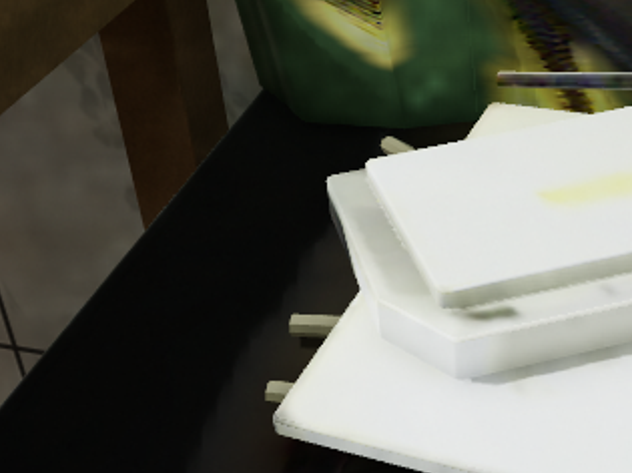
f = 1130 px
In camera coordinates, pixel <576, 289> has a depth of 30.7 cm.
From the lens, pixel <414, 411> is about 29.5 cm away.
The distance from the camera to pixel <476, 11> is 43.8 cm.
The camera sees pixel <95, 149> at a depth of 74.4 cm.
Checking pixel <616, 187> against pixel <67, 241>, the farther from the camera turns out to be pixel <67, 241>.
